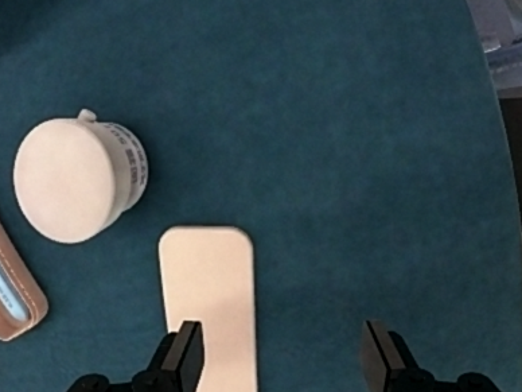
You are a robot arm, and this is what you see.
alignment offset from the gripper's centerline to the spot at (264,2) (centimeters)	0.9 to the left, 14.9 up
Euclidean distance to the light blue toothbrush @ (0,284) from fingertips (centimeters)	18.4
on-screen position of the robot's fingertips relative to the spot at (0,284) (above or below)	below
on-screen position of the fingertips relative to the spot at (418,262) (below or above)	below
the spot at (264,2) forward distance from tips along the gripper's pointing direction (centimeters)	5.4
